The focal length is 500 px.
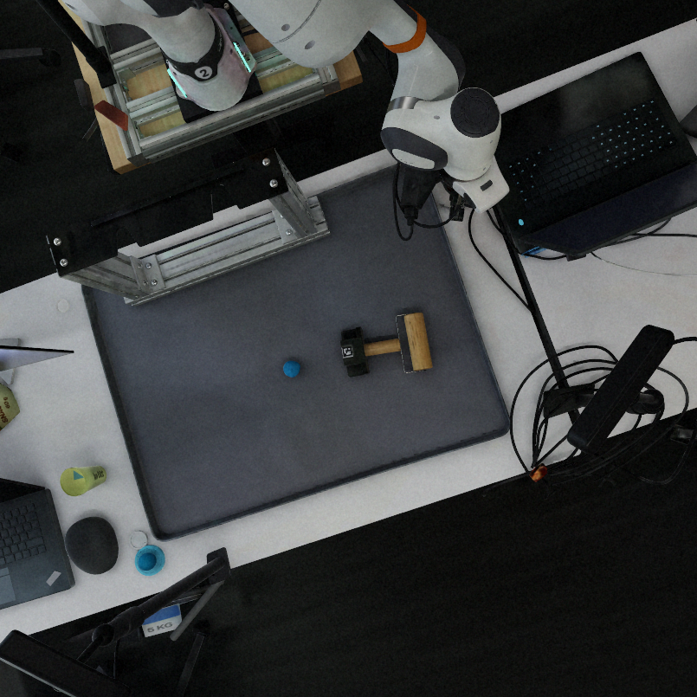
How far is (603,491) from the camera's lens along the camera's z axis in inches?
63.65

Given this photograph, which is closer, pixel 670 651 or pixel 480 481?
pixel 480 481

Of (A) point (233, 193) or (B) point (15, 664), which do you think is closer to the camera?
(B) point (15, 664)

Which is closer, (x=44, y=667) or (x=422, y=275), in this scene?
(x=44, y=667)

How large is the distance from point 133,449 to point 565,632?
4.918 feet

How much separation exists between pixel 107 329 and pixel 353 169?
66.4 centimetres

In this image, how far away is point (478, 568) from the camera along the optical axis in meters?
1.660

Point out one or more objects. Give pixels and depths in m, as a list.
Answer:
- black laptop (623,171): 0.987 m
- aluminium rack (88,254): 0.894 m
- green cup (80,484): 1.072 m
- monitor (3,362): 1.007 m

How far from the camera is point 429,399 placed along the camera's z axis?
1053mm

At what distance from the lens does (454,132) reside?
2.302 ft

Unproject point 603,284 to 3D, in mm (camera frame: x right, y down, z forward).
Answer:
(533, -133, 1000)

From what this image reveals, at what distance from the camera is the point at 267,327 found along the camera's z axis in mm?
1118

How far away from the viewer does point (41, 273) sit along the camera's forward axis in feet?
6.538

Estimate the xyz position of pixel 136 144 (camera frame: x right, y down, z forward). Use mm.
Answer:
(-471, -456, 1171)

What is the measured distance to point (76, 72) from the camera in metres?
2.034

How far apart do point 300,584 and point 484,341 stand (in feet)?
3.936

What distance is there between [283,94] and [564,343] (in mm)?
822

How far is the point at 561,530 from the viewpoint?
5.340 feet
